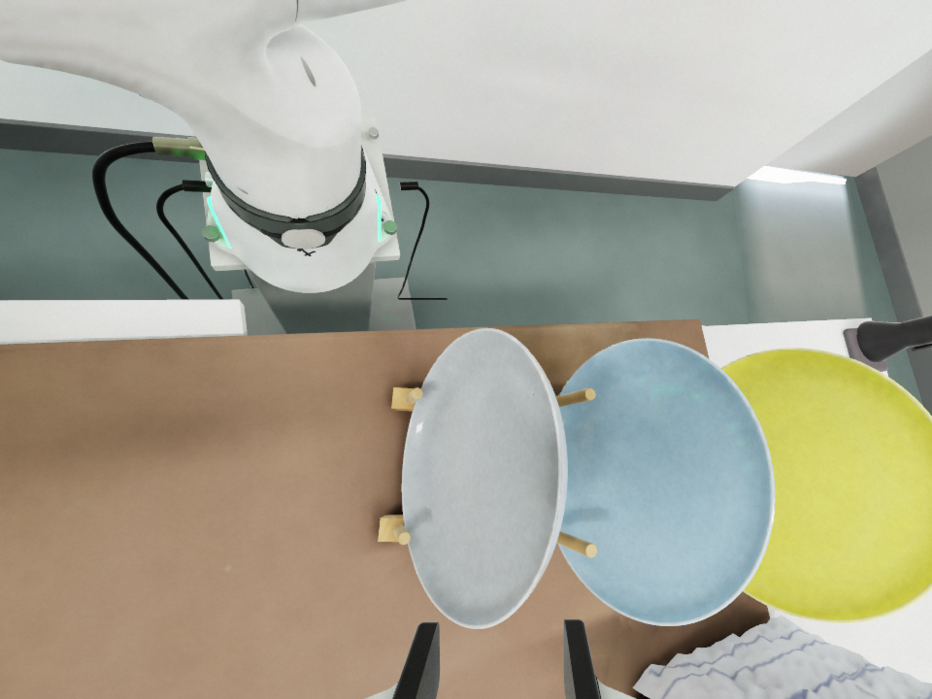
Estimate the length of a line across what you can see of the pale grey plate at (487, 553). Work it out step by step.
Physical size ≈ 18.4 cm
Opposite edges: (484, 328), (484, 628)
Size in pixels = 628 - 328 = 300 px
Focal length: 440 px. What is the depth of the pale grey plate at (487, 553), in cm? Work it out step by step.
Depth = focal length * physical size / size in pixels = 440 * 18.4 / 300 = 27.0 cm
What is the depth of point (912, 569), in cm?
26.4
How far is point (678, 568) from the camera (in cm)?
27.9
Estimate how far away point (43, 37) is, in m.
0.156
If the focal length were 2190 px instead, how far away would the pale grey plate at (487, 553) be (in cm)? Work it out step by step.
Depth = focal length * physical size / size in pixels = 2190 * 18.4 / 300 = 134.3 cm
